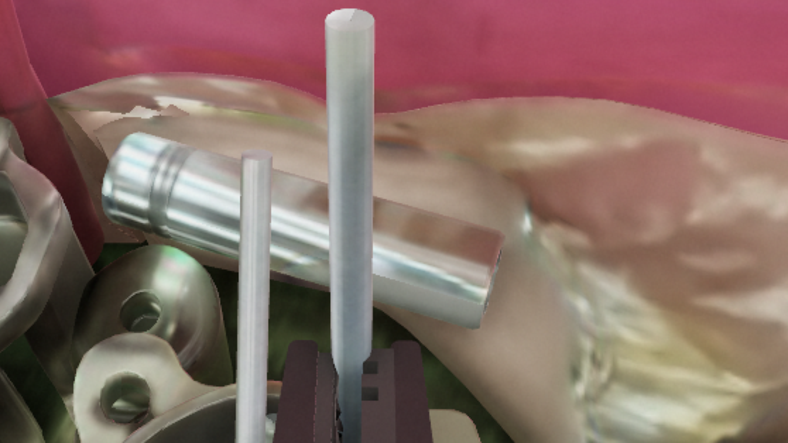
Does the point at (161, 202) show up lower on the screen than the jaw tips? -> No.
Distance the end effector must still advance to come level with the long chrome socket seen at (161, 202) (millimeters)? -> Approximately 96 millimeters.
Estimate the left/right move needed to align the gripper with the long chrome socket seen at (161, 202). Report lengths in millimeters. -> Left: 47 millimeters.
